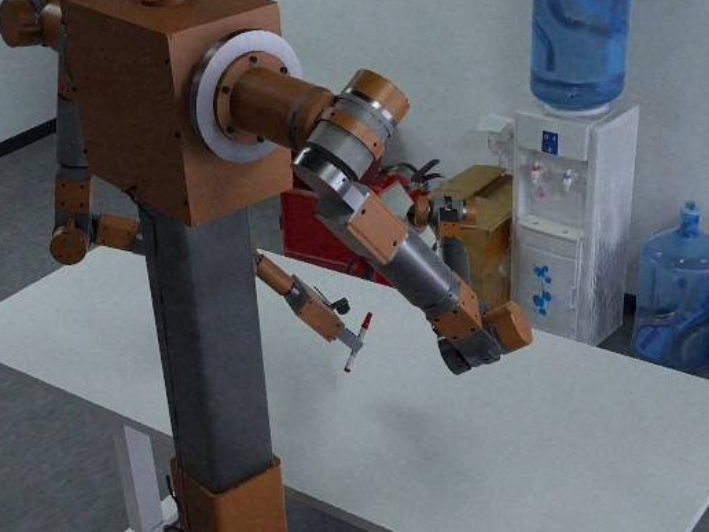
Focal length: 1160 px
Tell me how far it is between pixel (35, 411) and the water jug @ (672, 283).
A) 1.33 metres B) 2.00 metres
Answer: B) 2.00 metres
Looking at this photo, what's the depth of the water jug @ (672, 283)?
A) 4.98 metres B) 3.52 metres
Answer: B) 3.52 metres
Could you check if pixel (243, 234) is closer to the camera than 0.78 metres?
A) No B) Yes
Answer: A) No
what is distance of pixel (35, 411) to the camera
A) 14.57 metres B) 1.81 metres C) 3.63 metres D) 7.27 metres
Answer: C) 3.63 metres
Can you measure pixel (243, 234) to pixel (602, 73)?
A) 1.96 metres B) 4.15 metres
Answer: A) 1.96 metres
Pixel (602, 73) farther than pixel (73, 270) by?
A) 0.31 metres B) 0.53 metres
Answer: B) 0.53 metres
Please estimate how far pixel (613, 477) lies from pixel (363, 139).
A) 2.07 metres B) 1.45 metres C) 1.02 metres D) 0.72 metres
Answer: C) 1.02 metres
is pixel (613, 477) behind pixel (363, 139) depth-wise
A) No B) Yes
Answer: B) Yes
